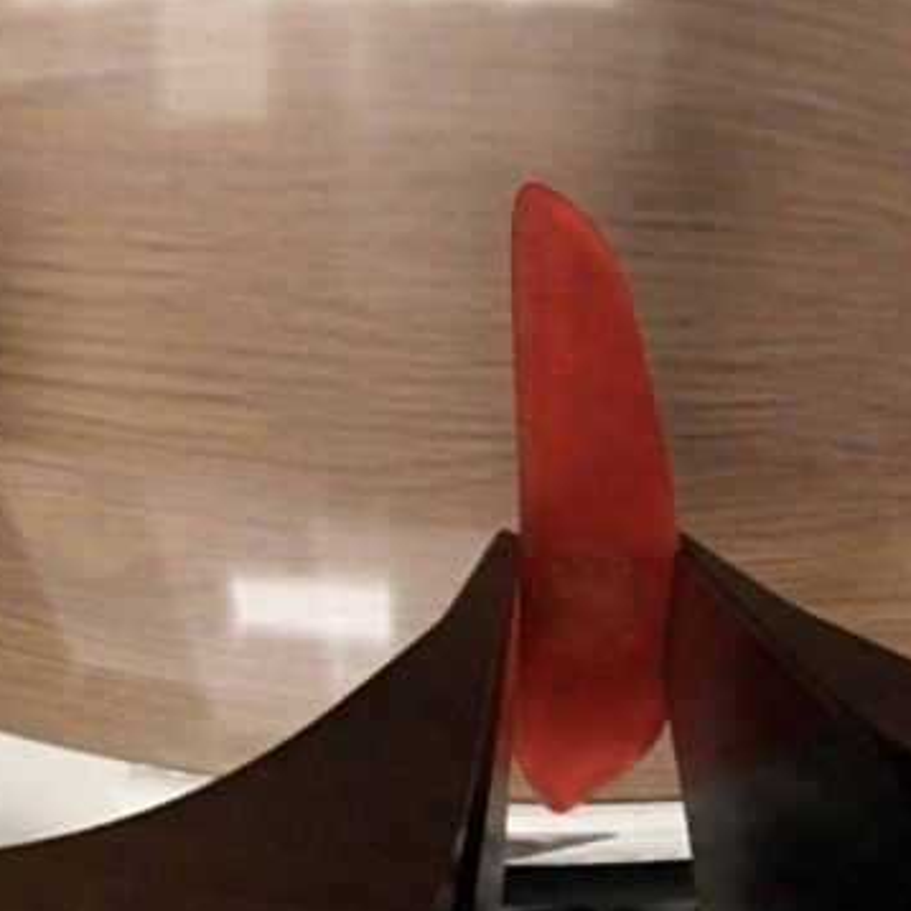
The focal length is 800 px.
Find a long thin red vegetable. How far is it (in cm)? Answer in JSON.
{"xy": [594, 543], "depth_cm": 9.8}
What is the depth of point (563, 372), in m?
0.090
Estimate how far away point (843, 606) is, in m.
0.183
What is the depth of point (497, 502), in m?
0.160
